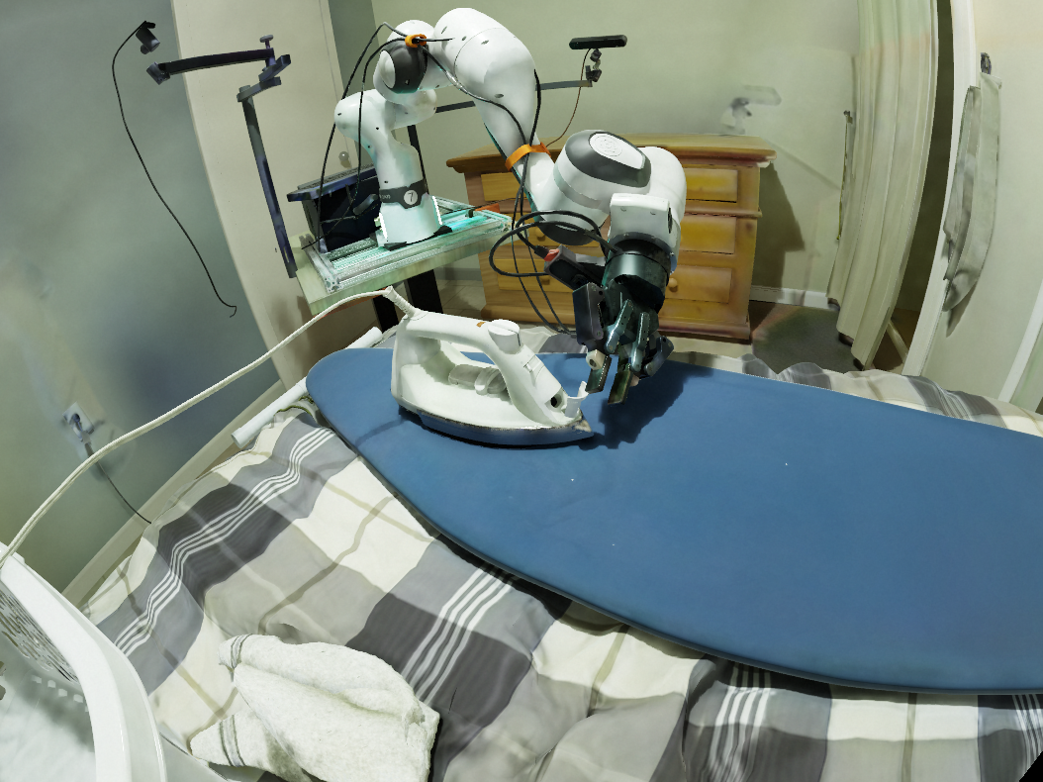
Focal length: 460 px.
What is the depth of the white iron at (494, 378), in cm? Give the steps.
Actual span ≈ 14.3 cm
Opposite edges: (487, 446), (501, 319)
Span in pixels = sqrt((501 - 487)^2 + (446 - 319)^2) = 128 px
Distance = focal length * actual span / span in pixels = 460 * 14.3 / 128 = 51.4 cm
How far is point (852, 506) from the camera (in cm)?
32.8
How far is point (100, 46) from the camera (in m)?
0.85
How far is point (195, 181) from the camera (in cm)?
141.5
